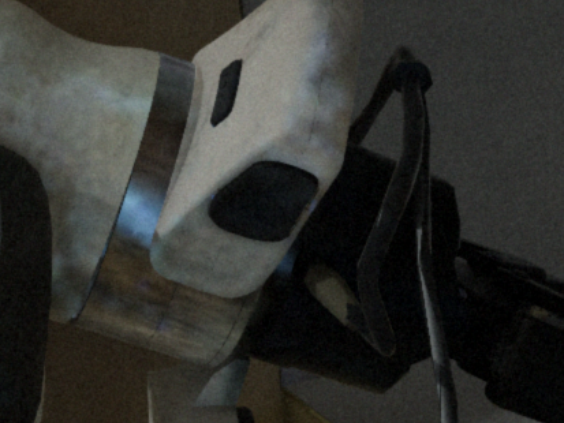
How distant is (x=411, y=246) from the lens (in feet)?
1.30

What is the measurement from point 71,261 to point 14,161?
0.04 meters

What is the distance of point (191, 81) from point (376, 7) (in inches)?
13.75

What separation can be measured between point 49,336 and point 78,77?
27.0 centimetres

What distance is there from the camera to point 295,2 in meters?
0.37

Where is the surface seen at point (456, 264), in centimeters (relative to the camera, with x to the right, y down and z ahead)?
(5.9, 1.8, 44.7)

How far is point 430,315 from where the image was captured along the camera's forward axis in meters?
0.35

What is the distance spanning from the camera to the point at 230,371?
41.3 centimetres

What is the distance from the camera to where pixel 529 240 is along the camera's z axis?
791 millimetres

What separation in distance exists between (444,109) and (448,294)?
0.36m

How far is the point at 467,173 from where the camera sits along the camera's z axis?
2.513 ft

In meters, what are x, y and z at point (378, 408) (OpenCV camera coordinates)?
(0.051, 0.103, 0.698)

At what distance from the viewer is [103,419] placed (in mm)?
652

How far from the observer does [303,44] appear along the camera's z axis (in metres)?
0.35

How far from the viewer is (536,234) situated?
31.17 inches

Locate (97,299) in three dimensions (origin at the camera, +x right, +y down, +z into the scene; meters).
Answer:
(-0.052, 0.025, 0.382)
